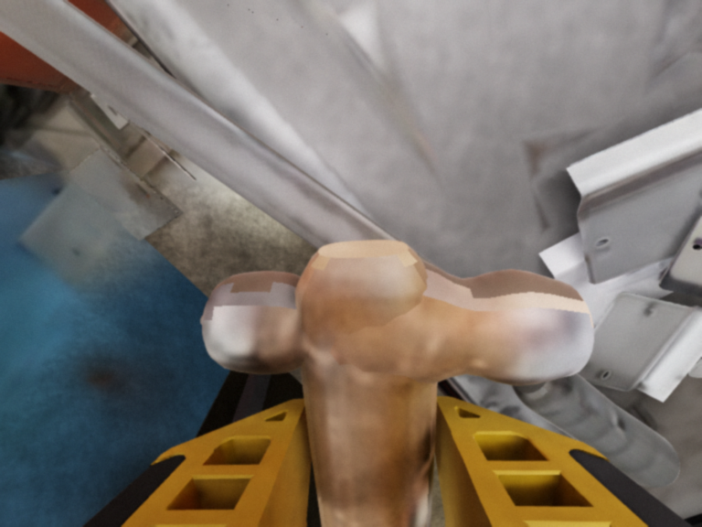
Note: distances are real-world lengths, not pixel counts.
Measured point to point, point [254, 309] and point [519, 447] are six centimetres apart.
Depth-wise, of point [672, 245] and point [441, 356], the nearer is point [441, 356].
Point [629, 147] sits thirteen centimetres from the camera.
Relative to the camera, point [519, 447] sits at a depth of seven centimetres.
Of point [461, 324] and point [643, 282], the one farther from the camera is point [643, 282].
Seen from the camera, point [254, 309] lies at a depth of six centimetres.
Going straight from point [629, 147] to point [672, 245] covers five centimetres.
